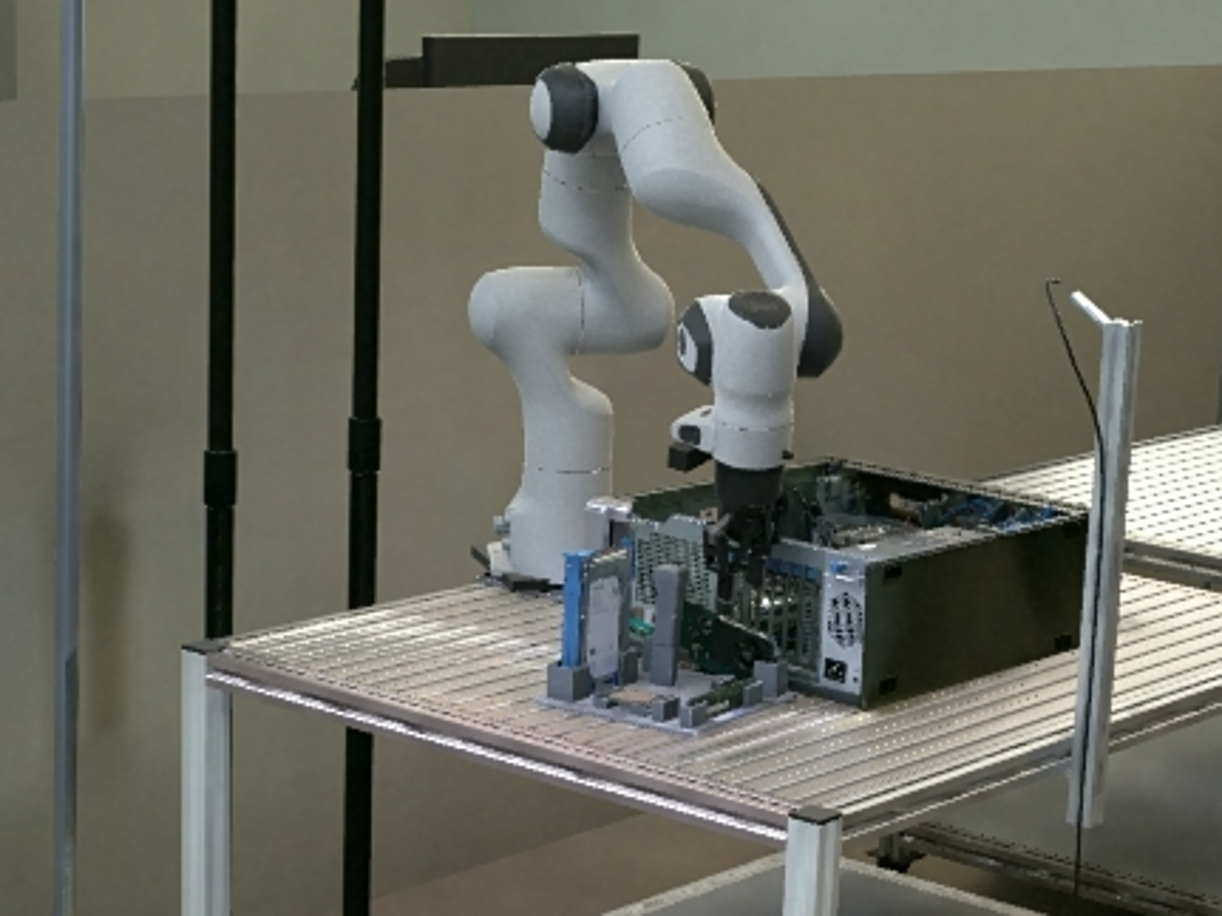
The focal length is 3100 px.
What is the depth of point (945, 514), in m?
3.85
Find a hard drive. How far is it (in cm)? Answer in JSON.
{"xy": [596, 639], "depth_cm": 341.4}
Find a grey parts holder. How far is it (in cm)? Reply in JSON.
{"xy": [690, 721], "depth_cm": 331.2}
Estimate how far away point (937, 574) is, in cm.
350.0
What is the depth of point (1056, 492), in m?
4.74
